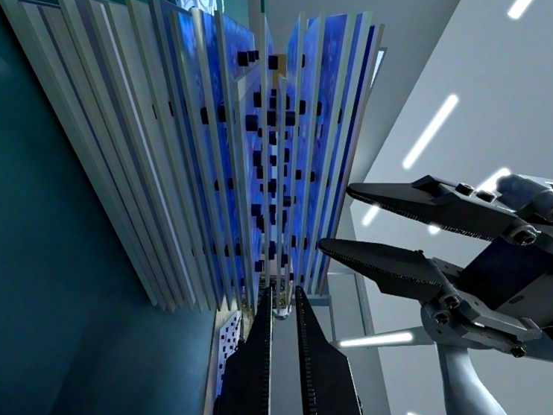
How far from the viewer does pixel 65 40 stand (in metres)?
0.077

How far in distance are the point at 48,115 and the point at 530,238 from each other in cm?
19.0

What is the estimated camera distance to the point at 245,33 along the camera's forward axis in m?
0.128

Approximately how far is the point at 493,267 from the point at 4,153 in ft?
0.683

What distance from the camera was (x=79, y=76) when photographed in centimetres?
8.3

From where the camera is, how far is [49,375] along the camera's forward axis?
0.091m

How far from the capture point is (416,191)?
9.0 centimetres

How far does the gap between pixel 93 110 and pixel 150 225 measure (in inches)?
2.22

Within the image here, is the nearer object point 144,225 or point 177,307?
point 144,225

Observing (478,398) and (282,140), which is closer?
(282,140)

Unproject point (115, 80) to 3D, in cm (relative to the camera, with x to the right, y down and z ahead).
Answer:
(-5.8, -4.6, 8.2)

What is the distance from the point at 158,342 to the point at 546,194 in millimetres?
239

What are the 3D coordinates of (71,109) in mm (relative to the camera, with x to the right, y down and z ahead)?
(-79, -37, 87)

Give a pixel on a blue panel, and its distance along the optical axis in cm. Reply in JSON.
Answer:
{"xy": [283, 153], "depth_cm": 8.8}

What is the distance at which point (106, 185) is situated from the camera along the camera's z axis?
105 millimetres

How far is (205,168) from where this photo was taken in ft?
0.333

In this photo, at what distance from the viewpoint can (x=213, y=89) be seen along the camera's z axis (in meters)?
0.089

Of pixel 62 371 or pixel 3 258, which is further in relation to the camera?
pixel 62 371
